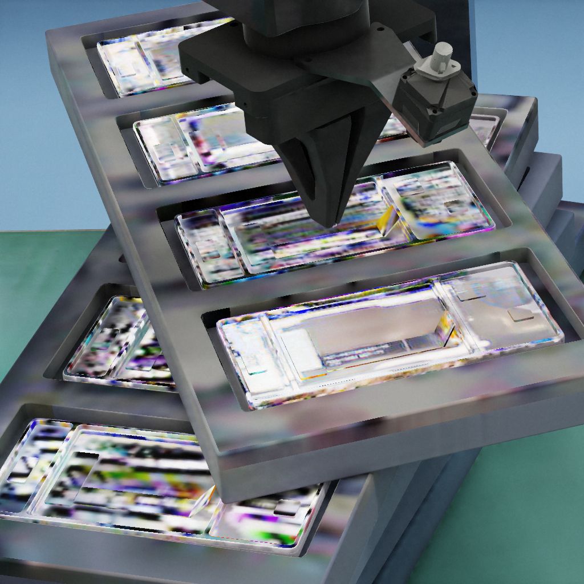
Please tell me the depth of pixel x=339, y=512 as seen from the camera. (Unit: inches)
About 40.5 inches.
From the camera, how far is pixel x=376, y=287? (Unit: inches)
About 44.5 inches.
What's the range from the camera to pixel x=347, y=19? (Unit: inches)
About 40.3 inches.
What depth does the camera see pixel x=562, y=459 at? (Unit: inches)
About 48.7 inches.
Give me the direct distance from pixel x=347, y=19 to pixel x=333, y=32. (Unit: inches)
About 0.3 inches.
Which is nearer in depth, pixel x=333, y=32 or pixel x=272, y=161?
Pixel x=333, y=32.
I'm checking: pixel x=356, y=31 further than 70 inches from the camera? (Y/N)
N.
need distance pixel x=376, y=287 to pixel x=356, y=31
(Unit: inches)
About 5.9 inches.
